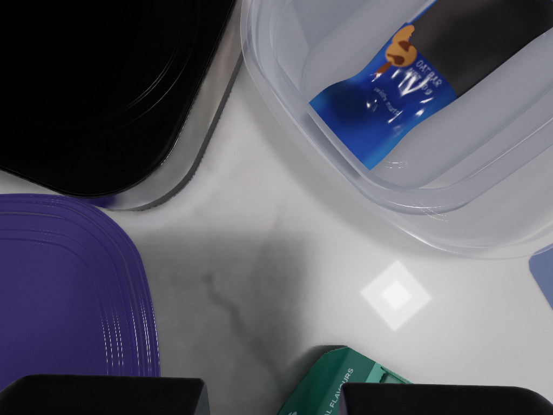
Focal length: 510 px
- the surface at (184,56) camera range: 210 millimetres
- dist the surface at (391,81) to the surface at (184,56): 91 millimetres
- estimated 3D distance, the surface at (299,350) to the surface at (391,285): 52 millimetres
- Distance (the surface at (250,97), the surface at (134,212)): 81 millimetres
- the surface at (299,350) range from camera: 237 millimetres
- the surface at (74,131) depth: 210 millimetres
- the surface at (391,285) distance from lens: 238 millimetres
